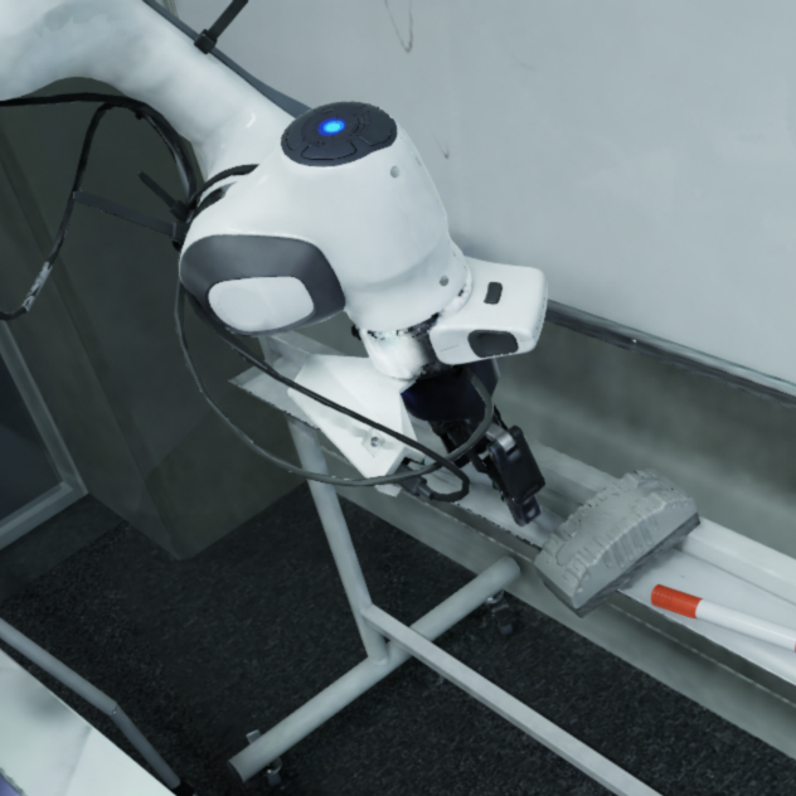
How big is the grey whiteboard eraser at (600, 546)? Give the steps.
Actual size ≈ 14.0 cm
Opposite edges: (548, 588), (677, 486)
Size in pixels = √((677 - 548)² + (588 - 486)²) = 164 px
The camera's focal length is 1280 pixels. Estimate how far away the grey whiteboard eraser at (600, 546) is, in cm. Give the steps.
Depth = focal length × actual size / size in pixels = 1280 × 14.0 / 164 = 109.3 cm
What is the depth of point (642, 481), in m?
1.089
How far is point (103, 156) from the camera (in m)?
1.985
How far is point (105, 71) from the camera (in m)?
0.835
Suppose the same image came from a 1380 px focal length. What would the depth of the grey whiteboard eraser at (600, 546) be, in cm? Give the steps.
Depth = focal length × actual size / size in pixels = 1380 × 14.0 / 164 = 117.8 cm
